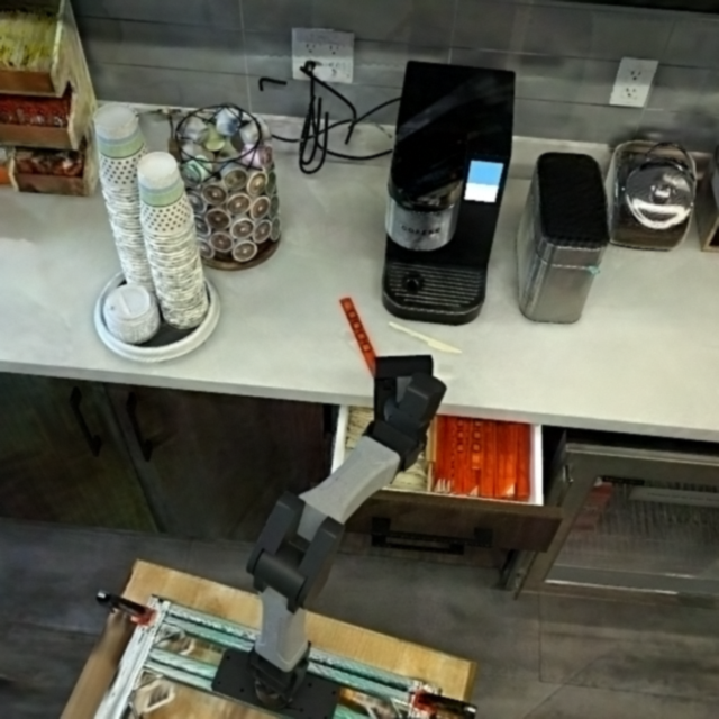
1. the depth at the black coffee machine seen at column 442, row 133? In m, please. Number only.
1.57
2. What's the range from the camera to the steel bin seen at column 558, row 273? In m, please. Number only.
1.63
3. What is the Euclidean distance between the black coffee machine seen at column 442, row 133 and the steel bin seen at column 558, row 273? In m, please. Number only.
0.33
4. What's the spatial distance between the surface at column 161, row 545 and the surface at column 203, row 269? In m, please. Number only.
0.91
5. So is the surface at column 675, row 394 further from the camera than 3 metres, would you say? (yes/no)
no
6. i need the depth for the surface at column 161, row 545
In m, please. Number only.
2.39
